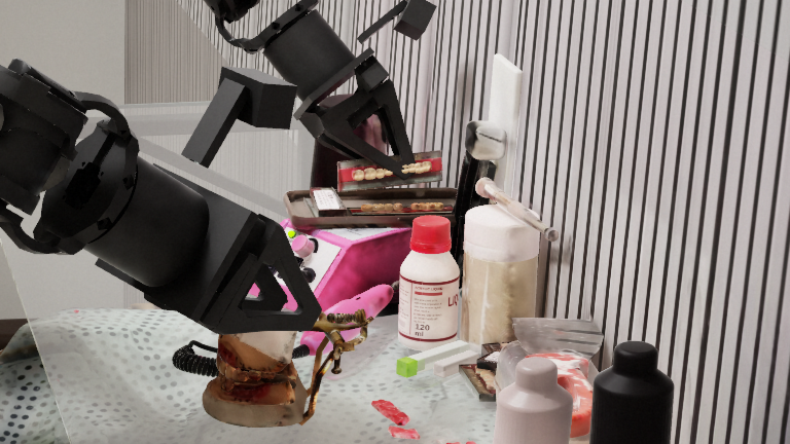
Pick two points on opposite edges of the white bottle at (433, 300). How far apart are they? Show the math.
Real size ~ 4.5 cm
Opposite edges: (399, 300), (458, 301)
Apparent size = sqrt((458 - 399)**2 + (301 - 300)**2) = 59 px
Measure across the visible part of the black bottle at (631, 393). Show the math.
Real size ~ 4.7 cm
Opposite edges: (592, 391), (673, 396)
Apparent size = sqrt((673 - 592)**2 + (396 - 391)**2) = 81 px
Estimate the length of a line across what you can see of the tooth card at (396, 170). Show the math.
Real size ~ 8.7 cm
Opposite edges: (337, 177), (442, 165)
Apparent size = sqrt((442 - 337)**2 + (177 - 165)**2) = 106 px
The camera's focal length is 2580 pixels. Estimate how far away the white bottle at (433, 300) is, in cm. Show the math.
Distance = focal length * real size / apparent size = 2580 * 4.5 / 59 = 196.8 cm
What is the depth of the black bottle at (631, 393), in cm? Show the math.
Distance = focal length * real size / apparent size = 2580 * 4.7 / 81 = 149.7 cm
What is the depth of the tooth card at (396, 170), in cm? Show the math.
Distance = focal length * real size / apparent size = 2580 * 8.7 / 106 = 211.8 cm
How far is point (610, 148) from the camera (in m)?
1.817
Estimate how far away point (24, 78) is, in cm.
127.9
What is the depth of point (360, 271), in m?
2.043
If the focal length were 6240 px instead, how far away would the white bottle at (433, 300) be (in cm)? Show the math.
Distance = focal length * real size / apparent size = 6240 * 4.5 / 59 = 475.9 cm
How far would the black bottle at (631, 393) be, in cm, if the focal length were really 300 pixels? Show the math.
Distance = focal length * real size / apparent size = 300 * 4.7 / 81 = 17.4 cm
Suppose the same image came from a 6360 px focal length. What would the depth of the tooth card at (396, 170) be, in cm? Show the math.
Distance = focal length * real size / apparent size = 6360 * 8.7 / 106 = 522.0 cm
